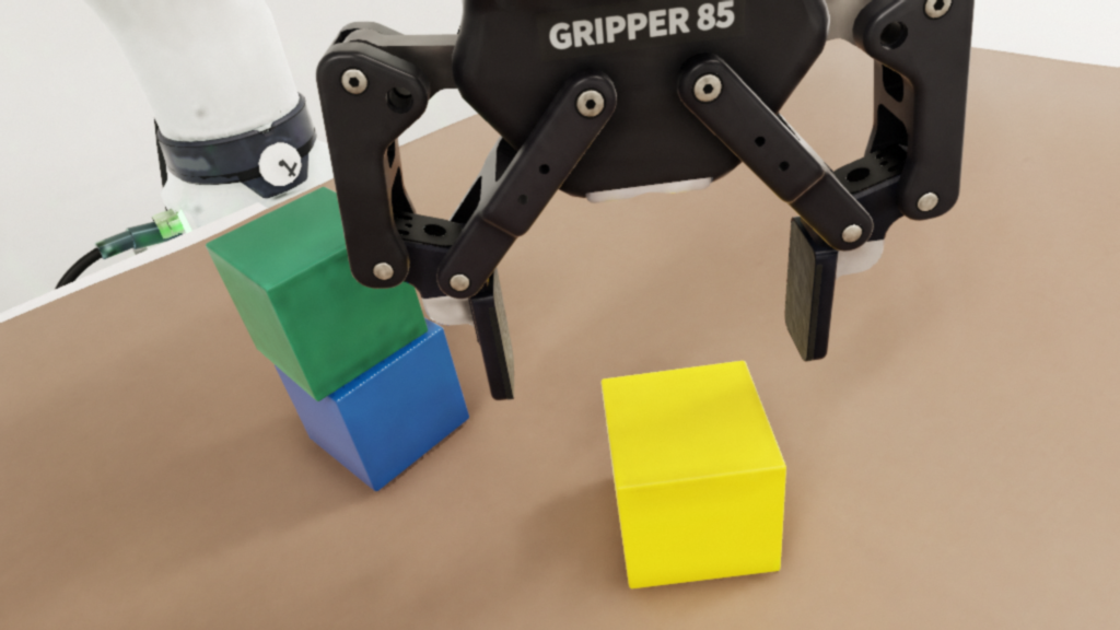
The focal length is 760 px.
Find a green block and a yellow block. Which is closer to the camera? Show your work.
Green block: pixel (301, 294), depth ≈ 24.2 cm
Yellow block: pixel (722, 489), depth ≈ 21.9 cm
Compare the depths: 21.9 < 24.2
Closer: yellow block
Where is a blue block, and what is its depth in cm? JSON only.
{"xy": [370, 413], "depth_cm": 27.5}
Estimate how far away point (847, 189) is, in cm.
19.5
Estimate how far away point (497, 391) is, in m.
0.22
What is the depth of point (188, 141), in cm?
58.2
